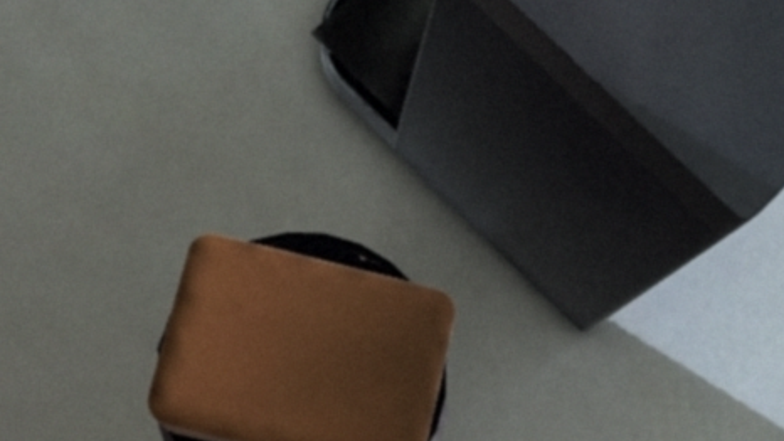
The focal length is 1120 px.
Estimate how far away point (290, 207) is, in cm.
92.0
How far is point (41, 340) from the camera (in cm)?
89.4
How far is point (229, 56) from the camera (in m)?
0.940
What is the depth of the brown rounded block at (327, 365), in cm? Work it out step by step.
True size ≈ 13.6 cm
Opposite edges: (168, 326), (437, 393)
Apparent size = sqrt((437 - 168)^2 + (393 - 326)^2) = 277 px
Depth = focal length * true size / apparent size = 1120 * 13.6 / 277 = 55.0 cm
